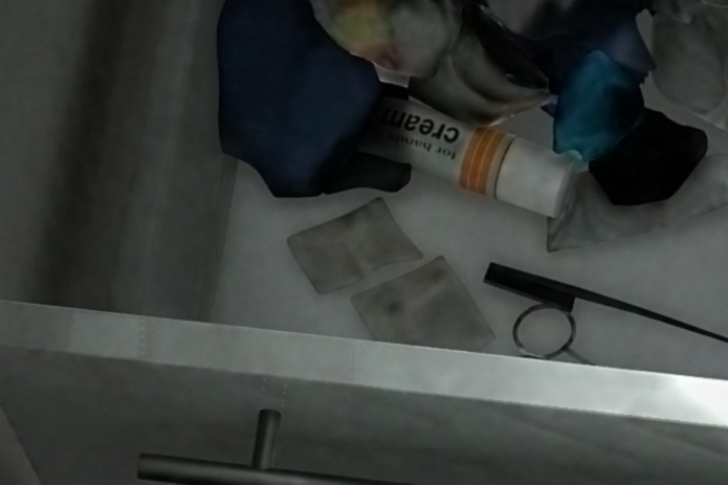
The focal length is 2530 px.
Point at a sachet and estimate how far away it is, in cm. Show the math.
Position in the image: (330, 248)
Edge pixels: (302, 270), (400, 227)
Size in the image = √((400 - 302)² + (270 - 227)²) = 107 px
Physical size ≈ 4.8 cm
Distance from the camera = focal length · physical size / size in the image = 2530 · 4.8 / 107 = 113.5 cm
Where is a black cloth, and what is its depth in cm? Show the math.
Position in the image: (641, 167)
Edge pixels: (608, 199), (684, 125)
Size in the image = √((684 - 608)² + (199 - 125)²) = 106 px
Physical size ≈ 4.9 cm
Distance from the camera = focal length · physical size / size in the image = 2530 · 4.9 / 106 = 117.0 cm
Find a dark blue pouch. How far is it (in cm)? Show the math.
Position in the image: (334, 95)
Edge pixels: (219, 81), (379, 78)
Size in the image = √((379 - 219)² + (81 - 78)²) = 160 px
Physical size ≈ 7.4 cm
Distance from the camera = focal length · physical size / size in the image = 2530 · 7.4 / 160 = 117.0 cm
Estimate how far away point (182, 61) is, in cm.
111.5
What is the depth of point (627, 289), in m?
1.130
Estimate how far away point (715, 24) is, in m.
1.147
